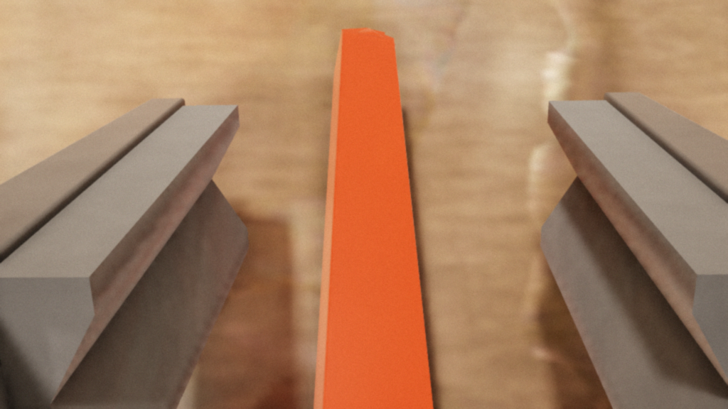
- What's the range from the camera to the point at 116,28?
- The depth is 0.145 metres.
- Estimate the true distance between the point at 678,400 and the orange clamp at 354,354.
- Roughly 0.051 metres.
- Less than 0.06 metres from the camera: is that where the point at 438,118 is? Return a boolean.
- false
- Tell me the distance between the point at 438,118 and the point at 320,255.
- Around 0.036 metres.
